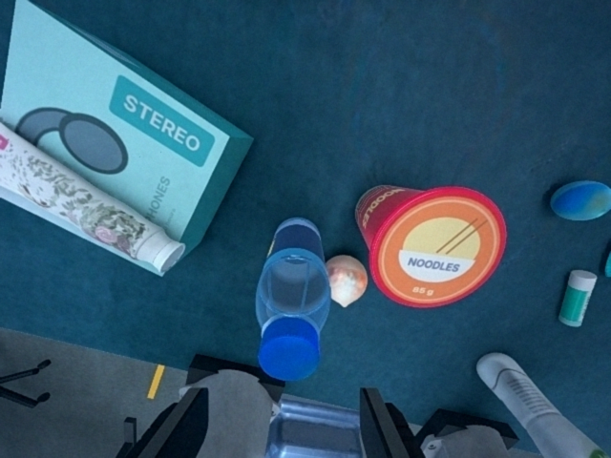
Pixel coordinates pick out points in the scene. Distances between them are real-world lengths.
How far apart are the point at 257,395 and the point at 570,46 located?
2.045 ft

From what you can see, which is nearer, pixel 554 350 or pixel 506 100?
pixel 506 100

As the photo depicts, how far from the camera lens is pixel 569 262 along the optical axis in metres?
0.324

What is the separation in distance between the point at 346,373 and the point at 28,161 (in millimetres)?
503

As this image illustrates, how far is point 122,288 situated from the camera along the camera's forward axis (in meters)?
0.337

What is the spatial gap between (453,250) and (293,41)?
0.859 feet

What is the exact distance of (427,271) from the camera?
0.180m

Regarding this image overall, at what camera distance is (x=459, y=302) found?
0.349m

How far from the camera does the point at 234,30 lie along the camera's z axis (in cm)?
22.4

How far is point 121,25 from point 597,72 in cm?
52.1

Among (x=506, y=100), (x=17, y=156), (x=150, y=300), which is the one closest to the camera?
(x=17, y=156)

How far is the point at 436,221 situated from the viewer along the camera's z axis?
0.164 metres

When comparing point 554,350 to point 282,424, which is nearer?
point 554,350

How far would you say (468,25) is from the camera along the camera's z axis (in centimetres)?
22.3

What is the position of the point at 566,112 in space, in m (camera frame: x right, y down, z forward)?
(0.310, -0.139, 0.252)

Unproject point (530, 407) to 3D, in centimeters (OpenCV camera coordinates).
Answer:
(32.9, 26.2, 31.1)

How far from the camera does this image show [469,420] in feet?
1.436
